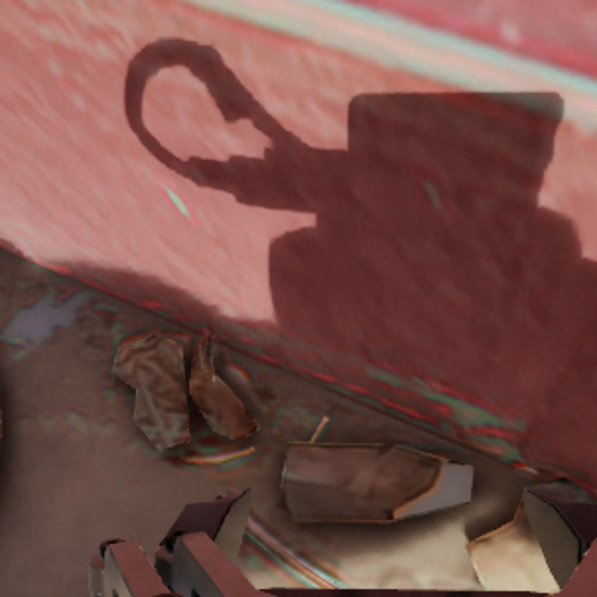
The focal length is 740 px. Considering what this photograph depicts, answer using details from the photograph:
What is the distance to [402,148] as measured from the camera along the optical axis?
0.544ft

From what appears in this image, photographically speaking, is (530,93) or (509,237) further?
(509,237)

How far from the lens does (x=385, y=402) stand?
29.1 centimetres

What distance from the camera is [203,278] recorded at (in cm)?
27.4

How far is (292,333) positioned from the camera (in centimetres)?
27.8

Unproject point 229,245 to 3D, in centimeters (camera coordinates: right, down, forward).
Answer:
(-2.2, -1.7, 24.3)

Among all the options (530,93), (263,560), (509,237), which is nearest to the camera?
(530,93)

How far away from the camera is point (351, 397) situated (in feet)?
0.99

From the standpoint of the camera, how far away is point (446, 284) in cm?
20.3

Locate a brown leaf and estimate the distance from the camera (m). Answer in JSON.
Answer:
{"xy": [166, 402], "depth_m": 0.303}

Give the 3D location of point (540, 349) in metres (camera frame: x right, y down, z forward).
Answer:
(0.070, 0.015, 0.207)

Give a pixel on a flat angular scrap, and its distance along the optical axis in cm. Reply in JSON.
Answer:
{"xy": [341, 481], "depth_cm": 28.1}

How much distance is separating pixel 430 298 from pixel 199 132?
0.257 ft

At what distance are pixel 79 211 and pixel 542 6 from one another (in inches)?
7.72

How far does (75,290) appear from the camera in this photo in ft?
1.12

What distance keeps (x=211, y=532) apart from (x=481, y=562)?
0.416 ft

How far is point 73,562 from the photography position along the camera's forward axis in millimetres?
283

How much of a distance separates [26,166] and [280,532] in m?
0.16

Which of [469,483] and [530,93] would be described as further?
[469,483]
